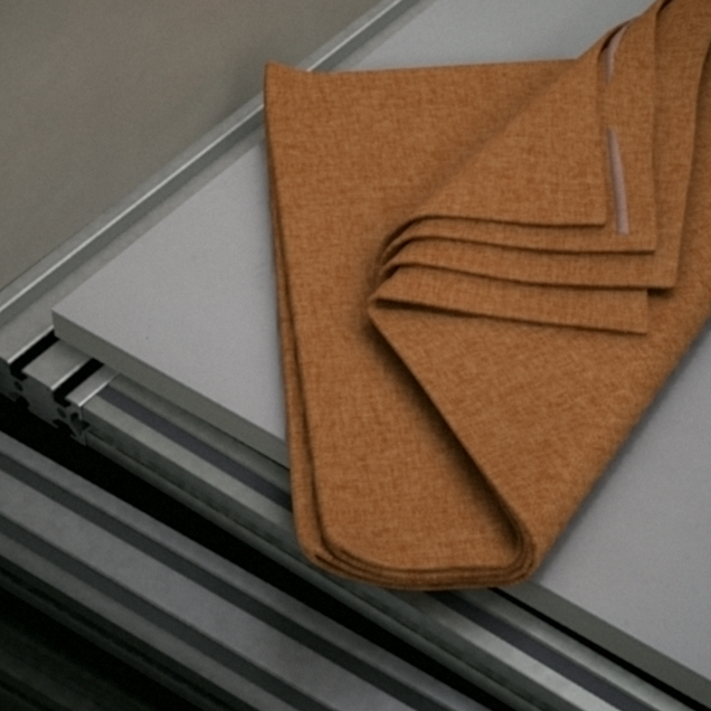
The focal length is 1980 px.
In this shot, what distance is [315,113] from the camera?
1.08 metres

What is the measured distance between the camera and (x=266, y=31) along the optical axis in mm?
1118

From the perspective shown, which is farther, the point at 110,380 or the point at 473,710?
the point at 110,380

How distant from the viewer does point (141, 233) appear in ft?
3.47

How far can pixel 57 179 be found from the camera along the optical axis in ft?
3.36

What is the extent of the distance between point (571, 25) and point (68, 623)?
18.25 inches

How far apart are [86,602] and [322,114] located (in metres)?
0.31

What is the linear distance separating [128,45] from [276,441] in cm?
23.2

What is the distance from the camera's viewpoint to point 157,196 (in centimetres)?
108.1

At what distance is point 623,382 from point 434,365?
8.8cm

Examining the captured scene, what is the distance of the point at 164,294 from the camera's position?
3.272 ft

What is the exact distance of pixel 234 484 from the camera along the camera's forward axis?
93.6cm

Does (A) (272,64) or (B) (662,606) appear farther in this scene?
(A) (272,64)

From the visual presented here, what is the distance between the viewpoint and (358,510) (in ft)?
2.90

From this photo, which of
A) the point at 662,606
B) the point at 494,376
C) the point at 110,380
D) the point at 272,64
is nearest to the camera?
the point at 662,606

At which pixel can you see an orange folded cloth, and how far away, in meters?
(399,224), 0.980 meters

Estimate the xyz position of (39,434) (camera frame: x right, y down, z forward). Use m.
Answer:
(-0.167, 0.042, 1.048)

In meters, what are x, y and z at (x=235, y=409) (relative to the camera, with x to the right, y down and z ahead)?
(-0.057, 0.026, 0.942)
